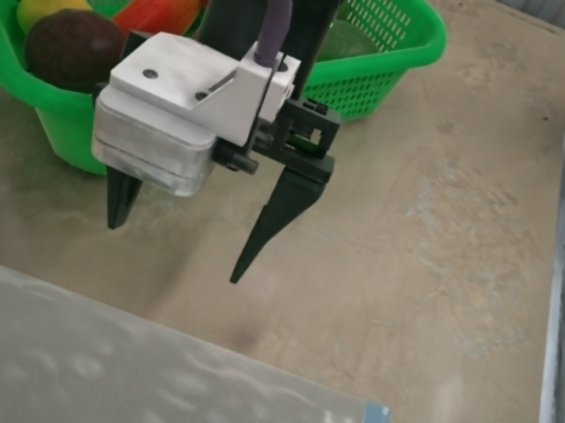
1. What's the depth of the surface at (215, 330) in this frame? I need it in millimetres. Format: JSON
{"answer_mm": 366}
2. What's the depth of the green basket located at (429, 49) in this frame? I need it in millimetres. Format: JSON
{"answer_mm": 460}
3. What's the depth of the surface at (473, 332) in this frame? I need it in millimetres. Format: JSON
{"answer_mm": 413}
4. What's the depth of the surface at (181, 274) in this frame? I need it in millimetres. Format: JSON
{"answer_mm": 388}
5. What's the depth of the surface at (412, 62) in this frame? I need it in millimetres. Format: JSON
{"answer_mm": 452}
